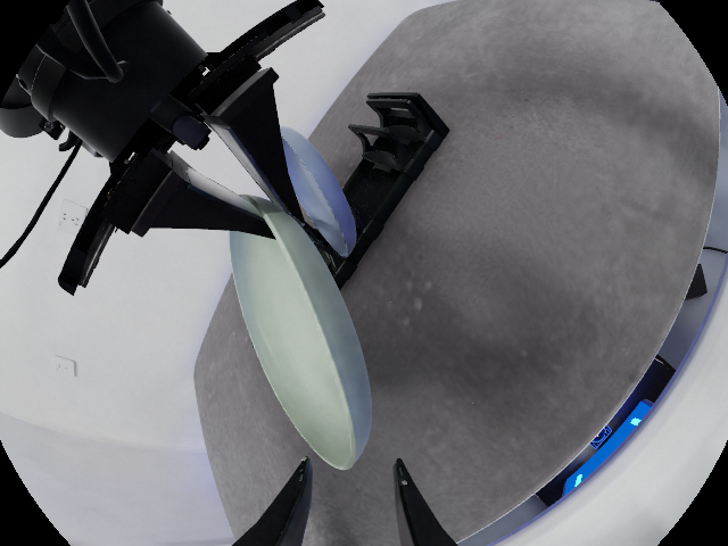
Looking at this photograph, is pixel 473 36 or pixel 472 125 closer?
pixel 472 125

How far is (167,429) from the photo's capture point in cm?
87.7

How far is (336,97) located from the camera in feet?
2.087

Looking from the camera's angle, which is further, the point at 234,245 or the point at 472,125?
the point at 472,125

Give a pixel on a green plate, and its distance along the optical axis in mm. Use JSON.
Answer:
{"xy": [294, 337], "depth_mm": 210}

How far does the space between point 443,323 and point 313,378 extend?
137 mm

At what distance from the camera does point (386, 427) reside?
267 mm

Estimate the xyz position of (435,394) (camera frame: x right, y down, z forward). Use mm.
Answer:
(69, 118, 244)

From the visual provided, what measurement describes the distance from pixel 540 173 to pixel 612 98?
0.479 ft

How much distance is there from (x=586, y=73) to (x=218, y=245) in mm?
846

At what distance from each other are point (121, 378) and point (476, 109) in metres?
1.228

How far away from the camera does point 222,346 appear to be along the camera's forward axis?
645 mm

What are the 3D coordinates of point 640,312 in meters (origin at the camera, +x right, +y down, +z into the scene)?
(0.217, 0.031, 0.136)

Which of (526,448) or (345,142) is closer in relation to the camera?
(526,448)

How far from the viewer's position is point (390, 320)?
30.9cm

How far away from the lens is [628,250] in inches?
6.06

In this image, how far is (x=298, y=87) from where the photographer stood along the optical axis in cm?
57.4

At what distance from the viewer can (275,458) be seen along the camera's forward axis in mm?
375
